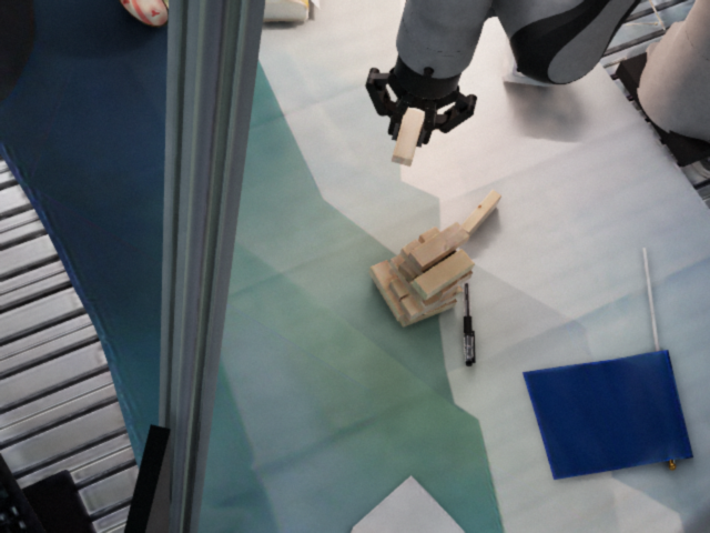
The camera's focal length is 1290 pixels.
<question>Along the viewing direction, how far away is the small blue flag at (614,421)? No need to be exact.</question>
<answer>About 1.6 m.</answer>
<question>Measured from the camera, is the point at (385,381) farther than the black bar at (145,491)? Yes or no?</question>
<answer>Yes.</answer>
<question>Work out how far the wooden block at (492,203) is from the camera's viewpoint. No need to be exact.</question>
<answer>About 1.7 m.</answer>
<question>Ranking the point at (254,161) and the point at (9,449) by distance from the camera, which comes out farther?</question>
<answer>The point at (254,161).</answer>
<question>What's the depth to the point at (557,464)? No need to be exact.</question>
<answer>About 1.5 m.</answer>
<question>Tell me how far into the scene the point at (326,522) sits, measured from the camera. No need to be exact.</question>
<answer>About 1.5 m.</answer>
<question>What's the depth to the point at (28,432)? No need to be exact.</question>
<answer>About 1.5 m.</answer>
